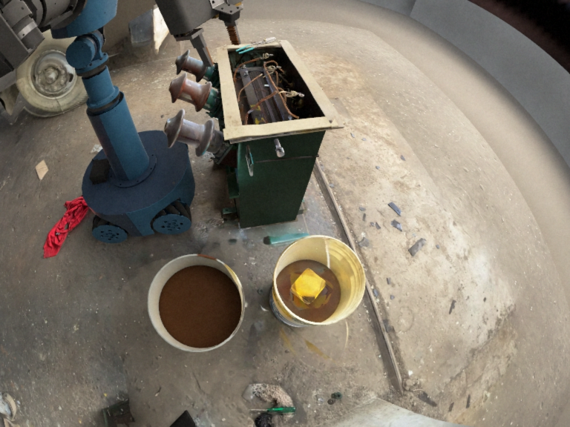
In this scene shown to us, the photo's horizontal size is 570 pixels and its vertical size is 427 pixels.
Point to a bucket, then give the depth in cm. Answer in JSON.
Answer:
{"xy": [190, 318], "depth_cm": 70.0}

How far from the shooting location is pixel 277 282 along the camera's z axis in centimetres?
92.2

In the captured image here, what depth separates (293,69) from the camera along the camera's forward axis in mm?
894

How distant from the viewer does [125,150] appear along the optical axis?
2.669 feet

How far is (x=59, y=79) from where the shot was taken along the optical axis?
1204 mm

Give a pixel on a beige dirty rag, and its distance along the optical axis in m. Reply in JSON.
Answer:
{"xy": [277, 396], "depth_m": 0.816}

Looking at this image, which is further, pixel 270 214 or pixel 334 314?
pixel 270 214

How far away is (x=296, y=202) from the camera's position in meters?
1.06

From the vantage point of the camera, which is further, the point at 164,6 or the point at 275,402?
the point at 275,402

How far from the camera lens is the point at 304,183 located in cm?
95.1

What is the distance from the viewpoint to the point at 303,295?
85.2 cm

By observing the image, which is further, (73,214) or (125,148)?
(73,214)

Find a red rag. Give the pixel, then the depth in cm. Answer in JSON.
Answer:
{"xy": [60, 233], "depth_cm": 98.2}

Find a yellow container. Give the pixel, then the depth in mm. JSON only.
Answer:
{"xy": [303, 287], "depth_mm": 865}

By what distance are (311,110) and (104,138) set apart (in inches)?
30.72

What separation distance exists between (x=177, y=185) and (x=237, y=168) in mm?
365

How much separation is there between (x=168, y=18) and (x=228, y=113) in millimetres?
440

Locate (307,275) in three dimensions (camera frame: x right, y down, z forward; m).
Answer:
(0.084, 0.230, 0.890)

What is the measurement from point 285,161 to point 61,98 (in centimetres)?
222.8

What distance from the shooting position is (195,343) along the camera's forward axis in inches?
26.04

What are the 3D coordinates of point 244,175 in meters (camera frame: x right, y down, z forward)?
(-0.136, -0.128, 0.810)

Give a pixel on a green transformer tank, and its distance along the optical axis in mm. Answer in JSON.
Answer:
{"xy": [254, 187], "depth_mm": 889}
